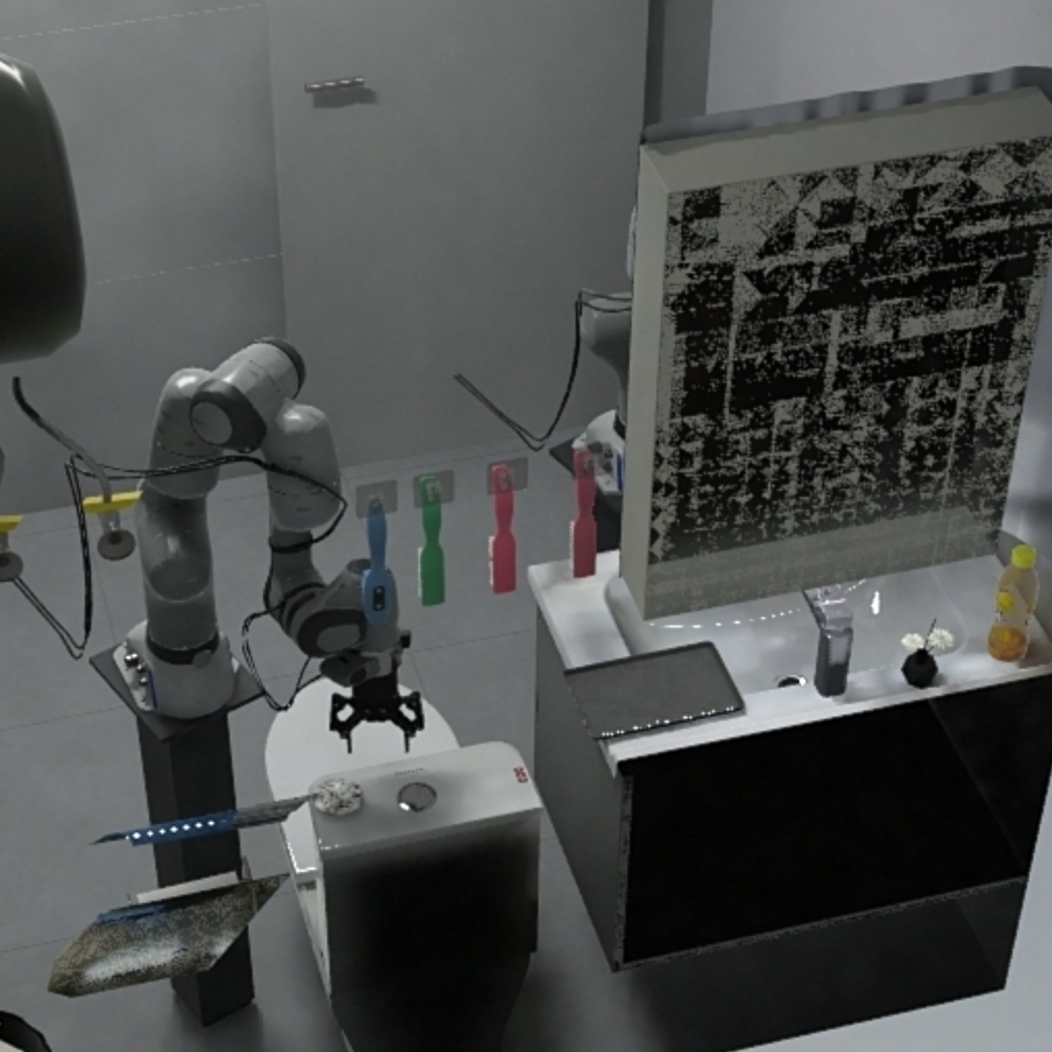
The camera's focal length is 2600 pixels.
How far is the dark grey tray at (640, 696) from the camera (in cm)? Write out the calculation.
Physical span ≈ 26.7 cm
Edge pixels: (577, 706), (730, 673)
Span in the image = √((730 - 577)² + (706 - 673)²) = 157 px
Depth = focal length × physical span / span in the image = 2600 × 26.7 / 157 = 442.2 cm
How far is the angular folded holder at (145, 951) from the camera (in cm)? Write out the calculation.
Physical span ≈ 35.9 cm
Edge pixels: (52, 969), (269, 900)
Span in the image = √((269 - 52)² + (969 - 900)²) = 228 px
Depth = focal length × physical span / span in the image = 2600 × 35.9 / 228 = 409.4 cm
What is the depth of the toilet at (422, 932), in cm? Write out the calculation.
Physical span ≈ 38.7 cm
Edge pixels: (317, 957), (538, 906)
Span in the image = √((538 - 317)² + (957 - 906)²) = 227 px
Depth = focal length × physical span / span in the image = 2600 × 38.7 / 227 = 443.3 cm
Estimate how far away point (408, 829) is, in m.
4.151
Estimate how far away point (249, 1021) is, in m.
4.828
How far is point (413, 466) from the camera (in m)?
6.007
